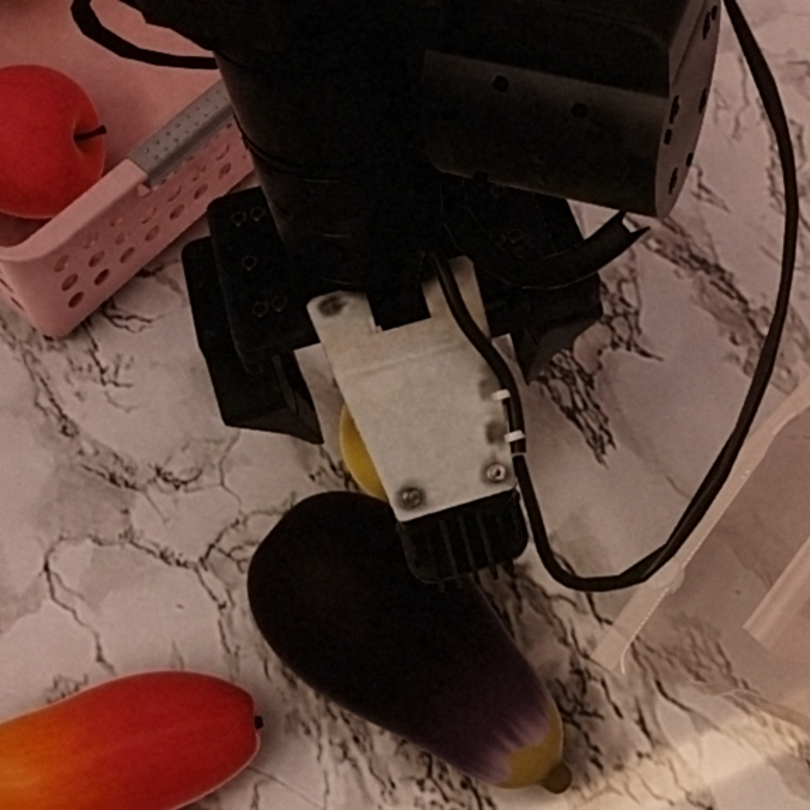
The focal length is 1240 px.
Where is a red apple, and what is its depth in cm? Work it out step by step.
Pixel: (3, 139)
Edges: (26, 64), (26, 217)
Size in the image = 217 - 64 = 153 px
Real size ≈ 6.3 cm
Depth = focal length × real size / size in the image = 1240 × 6.3 / 153 = 51.1 cm
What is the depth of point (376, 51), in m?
0.298
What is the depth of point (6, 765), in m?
0.420
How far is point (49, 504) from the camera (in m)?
0.505
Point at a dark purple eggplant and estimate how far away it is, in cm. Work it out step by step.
Pixel: (470, 689)
Edges: (273, 527), (566, 789)
Size in the image = √((566 - 273)² + (789 - 527)²) = 393 px
Real size ≈ 14.5 cm
Depth = focal length × real size / size in the image = 1240 × 14.5 / 393 = 45.8 cm
